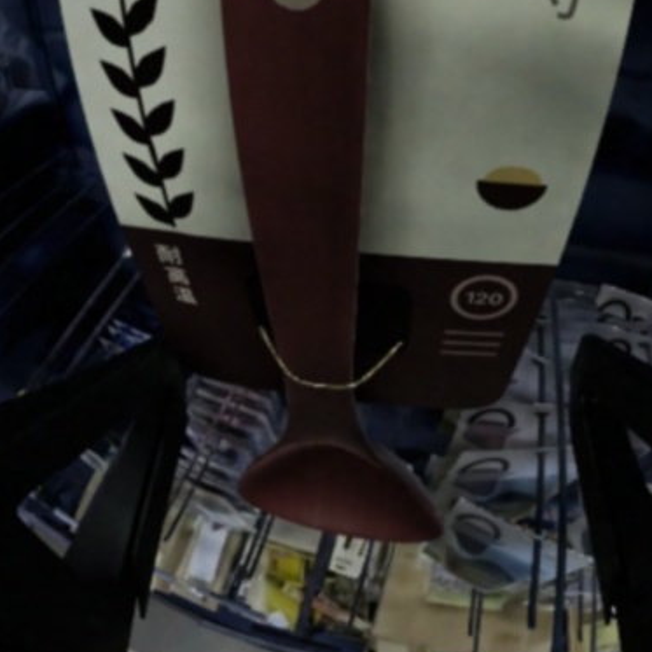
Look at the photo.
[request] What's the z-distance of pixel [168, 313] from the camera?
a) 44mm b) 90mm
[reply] b) 90mm
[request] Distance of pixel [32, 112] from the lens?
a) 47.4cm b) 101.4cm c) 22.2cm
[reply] a) 47.4cm
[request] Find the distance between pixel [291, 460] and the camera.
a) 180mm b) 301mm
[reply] a) 180mm
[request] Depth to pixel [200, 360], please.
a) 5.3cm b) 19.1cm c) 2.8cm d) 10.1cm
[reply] d) 10.1cm
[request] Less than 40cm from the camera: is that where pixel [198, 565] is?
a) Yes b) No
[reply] b) No
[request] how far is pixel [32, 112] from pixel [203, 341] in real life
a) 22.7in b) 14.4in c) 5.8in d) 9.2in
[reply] a) 22.7in
